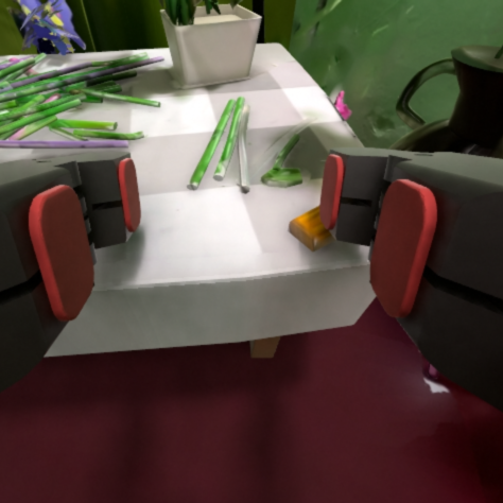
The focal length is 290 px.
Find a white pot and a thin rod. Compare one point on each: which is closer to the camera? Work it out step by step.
White pot: at (224, 40), depth ≈ 30.2 cm
Thin rod: at (25, 131), depth ≈ 25.3 cm
Comparison: 25.3 < 30.2
Closer to the camera: thin rod
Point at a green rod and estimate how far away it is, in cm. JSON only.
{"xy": [74, 103], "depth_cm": 26.7}
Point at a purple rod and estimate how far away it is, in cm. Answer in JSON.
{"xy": [55, 144], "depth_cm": 23.1}
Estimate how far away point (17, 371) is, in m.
0.065
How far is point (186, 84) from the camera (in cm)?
32.8
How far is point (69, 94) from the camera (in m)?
0.296
